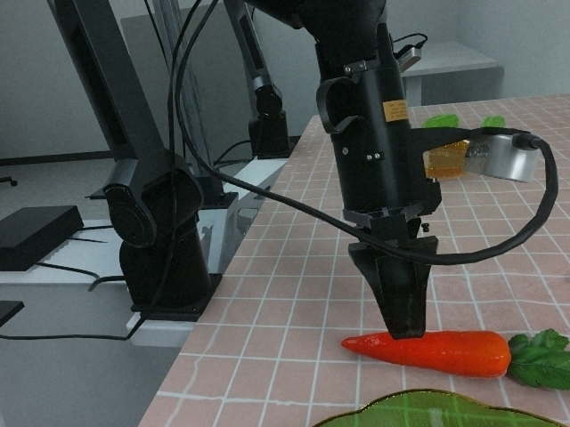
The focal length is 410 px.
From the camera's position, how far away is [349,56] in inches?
10.64

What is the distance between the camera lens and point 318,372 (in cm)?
38.3

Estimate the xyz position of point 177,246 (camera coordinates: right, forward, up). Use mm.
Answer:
(-121, 464, -38)

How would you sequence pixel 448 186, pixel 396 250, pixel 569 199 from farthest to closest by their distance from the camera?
1. pixel 448 186
2. pixel 569 199
3. pixel 396 250

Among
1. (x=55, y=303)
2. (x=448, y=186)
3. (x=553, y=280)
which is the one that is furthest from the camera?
(x=55, y=303)

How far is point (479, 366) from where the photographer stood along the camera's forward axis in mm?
338

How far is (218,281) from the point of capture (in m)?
0.535

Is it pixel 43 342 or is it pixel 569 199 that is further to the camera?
pixel 43 342

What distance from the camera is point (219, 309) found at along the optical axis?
1.608ft

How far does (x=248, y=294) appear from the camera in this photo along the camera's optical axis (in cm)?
51.0

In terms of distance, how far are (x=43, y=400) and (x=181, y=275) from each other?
712 mm

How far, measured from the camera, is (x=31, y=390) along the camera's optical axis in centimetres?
92.7

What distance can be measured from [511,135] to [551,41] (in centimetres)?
156.5

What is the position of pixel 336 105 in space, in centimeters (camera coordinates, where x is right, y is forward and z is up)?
(3.5, 28.4, 7.5)

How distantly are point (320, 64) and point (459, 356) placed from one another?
0.859 feet

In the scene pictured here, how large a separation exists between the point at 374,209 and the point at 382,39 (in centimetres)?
11.3

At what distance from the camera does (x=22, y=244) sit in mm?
843

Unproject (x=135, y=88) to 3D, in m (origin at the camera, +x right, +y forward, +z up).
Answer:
(-0.155, 0.429, 0.130)

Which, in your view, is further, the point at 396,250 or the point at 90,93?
the point at 90,93

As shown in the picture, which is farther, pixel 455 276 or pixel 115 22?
pixel 455 276

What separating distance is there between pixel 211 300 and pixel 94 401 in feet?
1.925

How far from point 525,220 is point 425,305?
398 mm

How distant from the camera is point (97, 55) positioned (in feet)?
1.286
